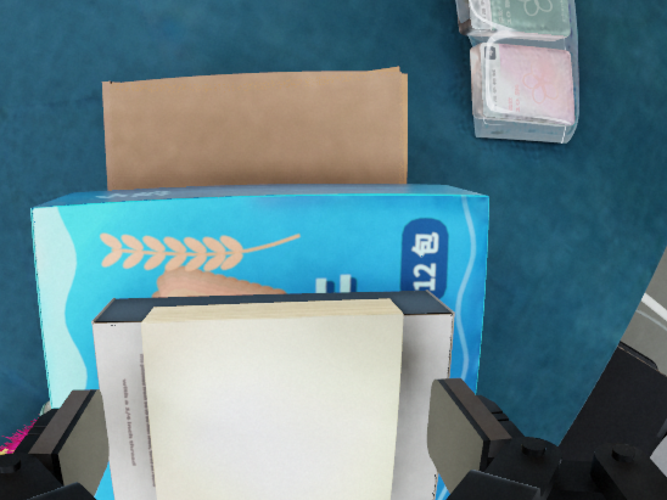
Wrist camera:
The extra depth of the cardboard box @ [346, 112] over the spot at pixel [414, 371] is 0.066 m.
The blue cookie box @ [180, 237] sits 0.192 m from the camera.
The depth at the spot at pixel [254, 121] is 0.239 m.
From where the picture was taken, the spot at pixel [133, 127] is about 0.233 m away.
The distance from the camera to the spot at pixel [155, 377] exceeds that to the spot at pixel [85, 477] by 0.032 m.
In this image, the depth of the spot at pixel [387, 37] is roughly 0.396 m.
The spot at pixel [104, 369] is at a depth of 0.165 m.
